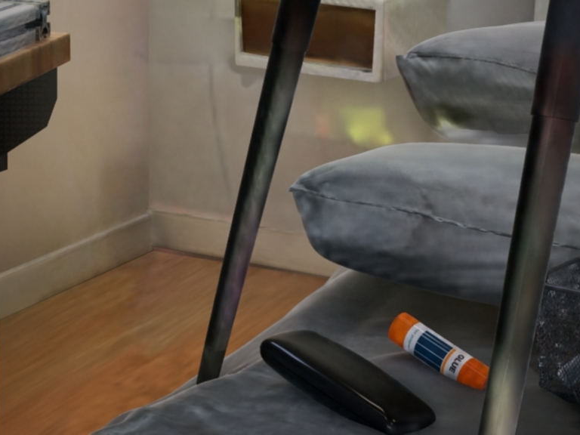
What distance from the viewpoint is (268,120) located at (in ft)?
4.11

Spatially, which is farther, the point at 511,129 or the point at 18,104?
the point at 511,129

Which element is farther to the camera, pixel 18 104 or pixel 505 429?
pixel 18 104

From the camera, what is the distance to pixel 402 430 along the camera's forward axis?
1154mm

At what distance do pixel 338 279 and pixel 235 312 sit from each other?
0.24m

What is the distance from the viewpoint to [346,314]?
4.757 ft

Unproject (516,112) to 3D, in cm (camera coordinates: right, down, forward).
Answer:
(24.1, -11.2, 157.2)

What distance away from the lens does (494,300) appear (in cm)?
138.4

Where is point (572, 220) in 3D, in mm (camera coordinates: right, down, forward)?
(253, 2, 1320)

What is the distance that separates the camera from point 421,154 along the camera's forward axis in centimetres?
141.3

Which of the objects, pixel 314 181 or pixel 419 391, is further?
pixel 314 181

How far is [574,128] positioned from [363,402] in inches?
12.86

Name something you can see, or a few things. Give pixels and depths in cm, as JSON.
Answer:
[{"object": "black case", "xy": [384, 403], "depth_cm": 116.7}, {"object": "glue stick", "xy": [405, 333], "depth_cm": 129.1}]

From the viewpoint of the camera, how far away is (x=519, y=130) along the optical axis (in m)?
1.59

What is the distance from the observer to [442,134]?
1633mm

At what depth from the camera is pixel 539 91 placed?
940 mm

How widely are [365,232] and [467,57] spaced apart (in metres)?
0.28

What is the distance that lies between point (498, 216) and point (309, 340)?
0.23m
